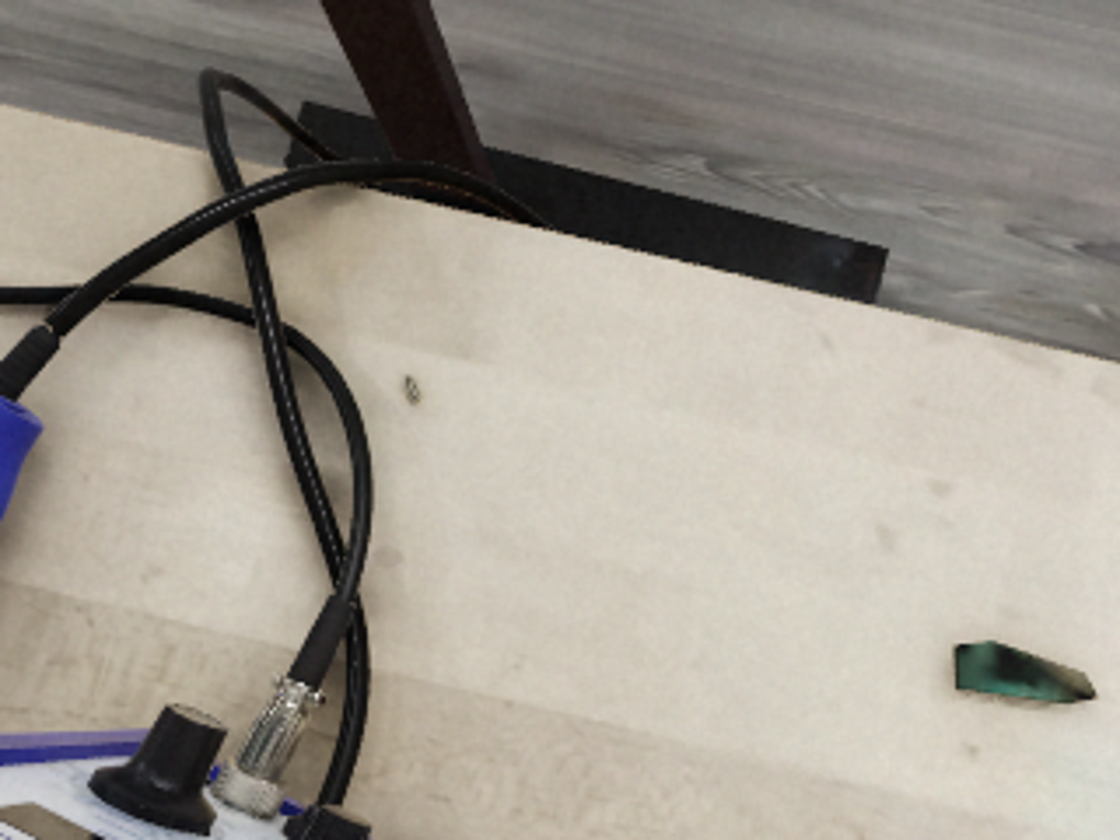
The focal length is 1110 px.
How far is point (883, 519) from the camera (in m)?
0.32
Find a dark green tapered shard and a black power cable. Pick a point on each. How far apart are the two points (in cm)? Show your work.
Dark green tapered shard: pixel (999, 670), depth: about 30.5 cm
Black power cable: pixel (117, 278), depth: about 29.2 cm
Offset in the image plane: about 25.9 cm
Depth offset = 30.5 - 29.2 = 1.3 cm
Distance = sqrt(offset in the image plane^2 + depth offset^2) = sqrt(25.9^2 + 1.3^2) = 25.9 cm
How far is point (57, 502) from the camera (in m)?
0.31
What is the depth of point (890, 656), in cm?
31.1
